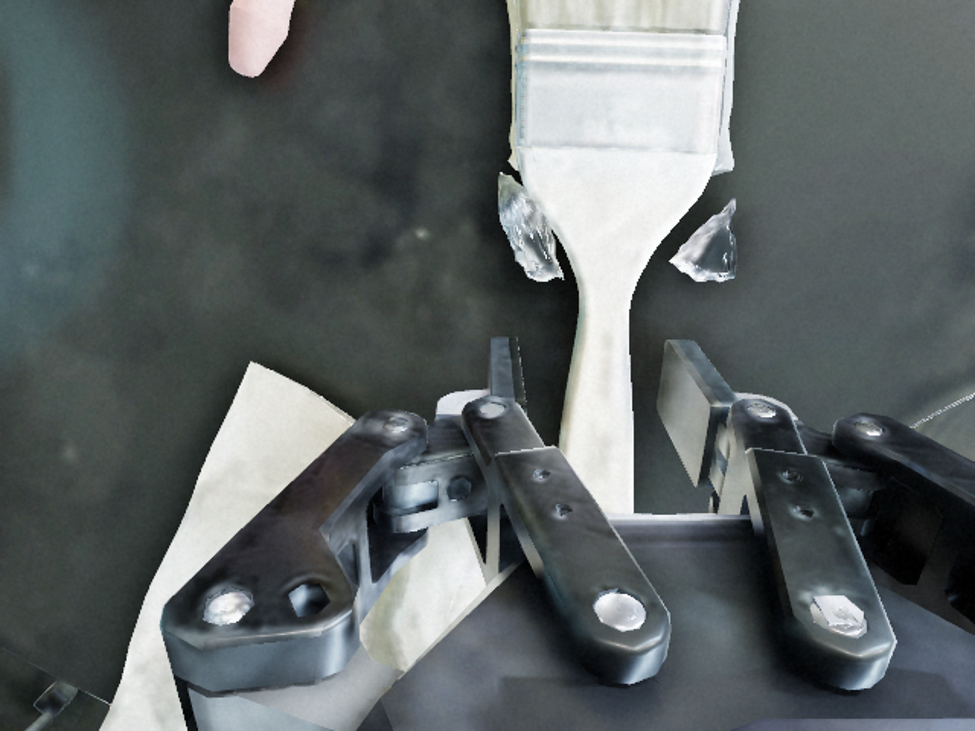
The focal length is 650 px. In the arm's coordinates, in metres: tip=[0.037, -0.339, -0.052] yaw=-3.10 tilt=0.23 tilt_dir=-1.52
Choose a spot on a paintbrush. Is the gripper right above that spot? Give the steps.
Paintbrush: pixel (607, 104)
Spot straight below the gripper: (582, 362)
Gap right in the image: about 0.001 m
Gap up in the image: about 0.066 m
Image right, in the arm's axes = (cos(yaw), sin(yaw)) = (cos(-3.10), sin(-3.10)) = (-0.999, -0.042)
Image up, in the arm's axes = (-sin(yaw), cos(yaw)) = (0.042, -0.999)
Move = gap right * image right + gap up * image up = 0.001 * (-0.999, -0.042) + 0.066 * (0.042, -0.999) = (0.002, -0.066) m
Target = tip + move = (0.037, -0.339) + (0.002, -0.066) = (0.039, -0.405) m
Length of the move = sqrt(0.002^2 + (-0.066)^2) = 0.066 m
Lined up (within 0.02 m)? 0.066 >= 0.02, so no
